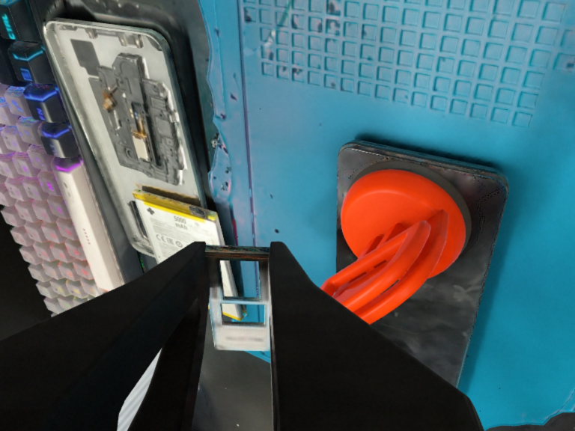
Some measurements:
Q1. Can you measure the silver phone back cover @ 90,43 to the dark grey phone component @ 134,102?
A1. 1.5 inches.

Q2. Compare the depth of the spot at pixel 98,66 and the orange suction cup @ 403,226. Which is farther?
A2. The spot at pixel 98,66.

Q3. Is distance camera to the black phone @ 478,169 smaller than 11 inches?
A3. Yes.

Q4. Find the real distance, not the image one, between the white sim tray @ 254,340 and the black phone @ 478,169.
A4. 4.9 inches.

Q5. Depth-wise, which is further back, the white sim tray @ 254,340 or the spot at pixel 406,82?
A5. The spot at pixel 406,82.

Q6. How far into the scene is the silver phone back cover @ 90,43, counting from the camera?
A6. 10.8 inches.

Q7. Compute the depth of the spot at pixel 94,138 in camera coordinates.
A7. 12.8 inches.

